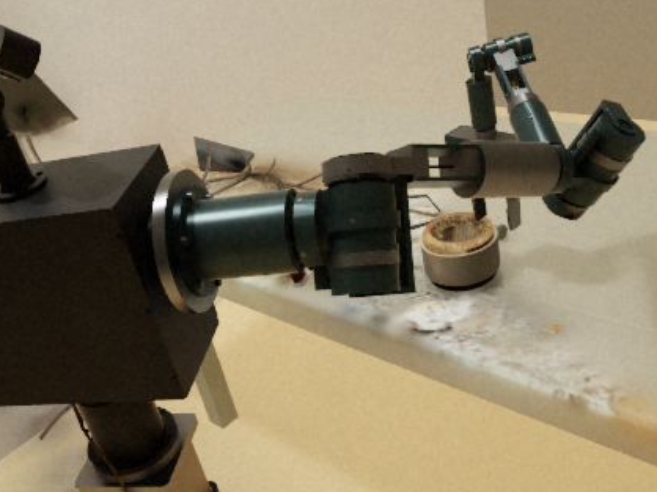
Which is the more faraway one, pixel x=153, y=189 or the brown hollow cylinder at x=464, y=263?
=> The brown hollow cylinder at x=464, y=263.
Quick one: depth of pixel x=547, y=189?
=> 99.8 cm.
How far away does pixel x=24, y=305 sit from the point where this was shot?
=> 91.0 cm.
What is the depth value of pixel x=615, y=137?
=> 99.9 cm.
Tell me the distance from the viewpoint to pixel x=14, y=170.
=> 89.4 cm.
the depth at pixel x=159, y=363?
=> 92.5 cm.
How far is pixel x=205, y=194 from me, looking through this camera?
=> 94.7 cm.
